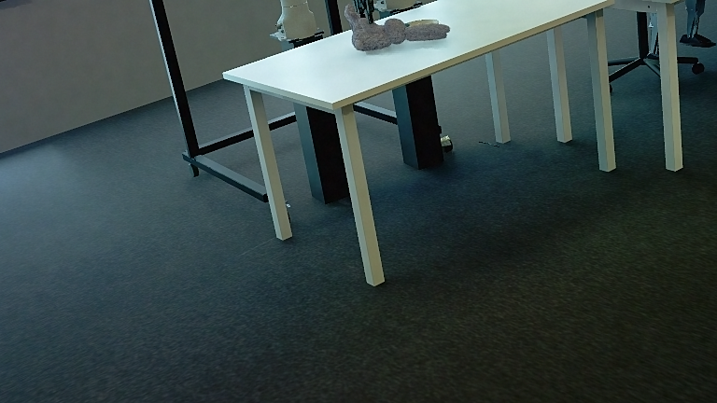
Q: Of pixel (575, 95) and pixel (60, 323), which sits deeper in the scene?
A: pixel (575, 95)
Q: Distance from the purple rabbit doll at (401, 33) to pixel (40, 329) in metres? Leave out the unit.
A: 1.81
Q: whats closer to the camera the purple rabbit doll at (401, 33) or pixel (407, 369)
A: pixel (407, 369)
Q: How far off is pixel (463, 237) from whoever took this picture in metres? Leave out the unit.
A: 4.14
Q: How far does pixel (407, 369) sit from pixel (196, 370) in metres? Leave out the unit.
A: 0.74
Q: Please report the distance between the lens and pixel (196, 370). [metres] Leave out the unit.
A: 3.54
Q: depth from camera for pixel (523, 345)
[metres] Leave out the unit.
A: 3.33
